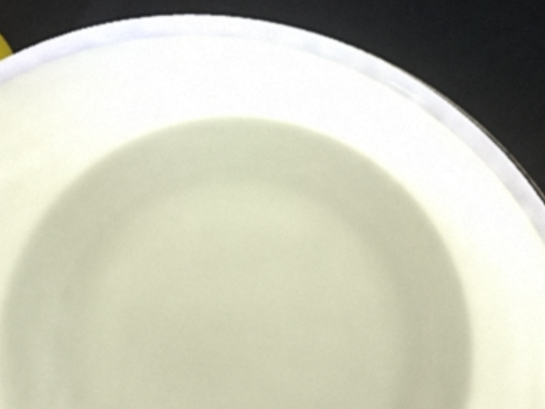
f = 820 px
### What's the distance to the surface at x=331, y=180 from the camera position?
roughly 6.3 inches

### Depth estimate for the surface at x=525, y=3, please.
roughly 10.9 inches

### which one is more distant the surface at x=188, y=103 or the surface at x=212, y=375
the surface at x=212, y=375

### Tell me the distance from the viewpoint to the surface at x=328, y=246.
roughly 6.4 inches

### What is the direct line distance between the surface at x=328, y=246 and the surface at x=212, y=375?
roughly 1.3 inches

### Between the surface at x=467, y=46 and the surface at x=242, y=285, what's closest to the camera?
the surface at x=242, y=285

